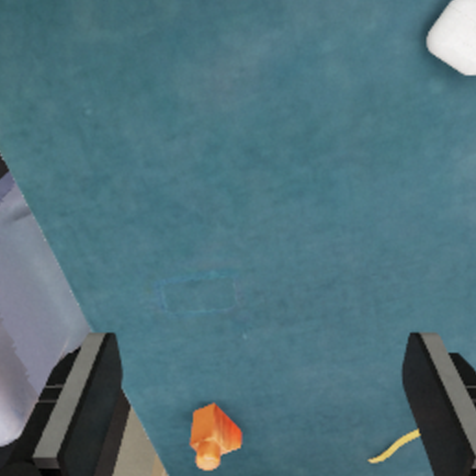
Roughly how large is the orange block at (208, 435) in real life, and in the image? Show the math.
Actual size ≈ 5.3 cm
Edge pixels: (193, 415), (223, 453)
Apparent size = sqrt((223 - 193)^2 + (453 - 415)^2) = 48 px
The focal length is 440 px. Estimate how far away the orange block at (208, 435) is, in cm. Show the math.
Distance = focal length * actual size / apparent size = 440 * 5.3 / 48 = 48.6 cm
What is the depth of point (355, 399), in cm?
51.8
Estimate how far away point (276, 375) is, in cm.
49.8
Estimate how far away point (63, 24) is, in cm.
32.8
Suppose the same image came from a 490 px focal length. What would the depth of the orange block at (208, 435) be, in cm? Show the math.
Distance = focal length * actual size / apparent size = 490 * 5.3 / 48 = 54.1 cm
